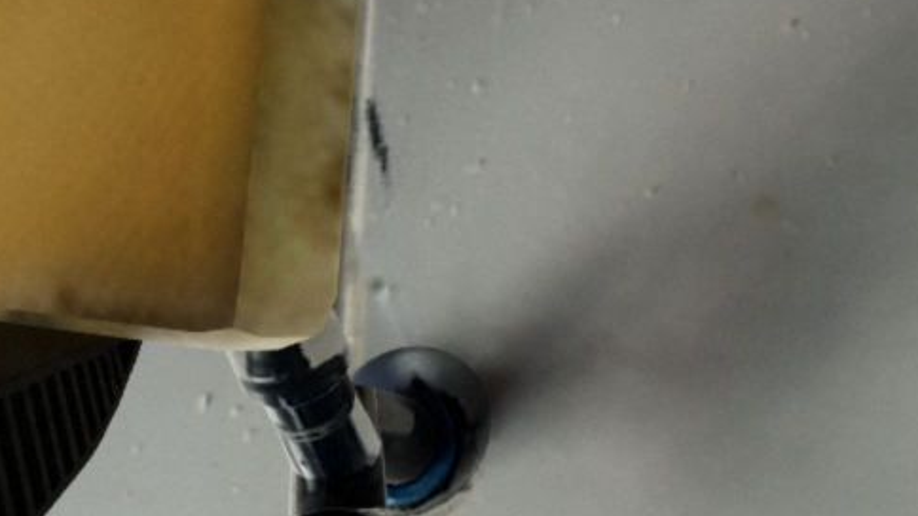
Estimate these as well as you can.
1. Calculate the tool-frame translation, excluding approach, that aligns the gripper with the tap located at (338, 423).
Right 9 mm, then down 66 mm
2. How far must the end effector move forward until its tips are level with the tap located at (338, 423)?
89 mm
